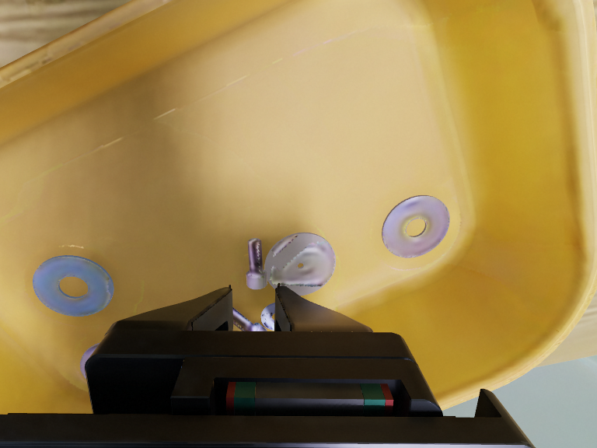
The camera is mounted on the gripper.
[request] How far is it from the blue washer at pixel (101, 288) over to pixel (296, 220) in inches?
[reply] The distance is about 3.7 inches.
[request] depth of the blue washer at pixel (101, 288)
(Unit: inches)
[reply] Roughly 6.6 inches from the viewpoint.
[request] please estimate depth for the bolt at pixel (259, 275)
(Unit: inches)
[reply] Approximately 6.8 inches.
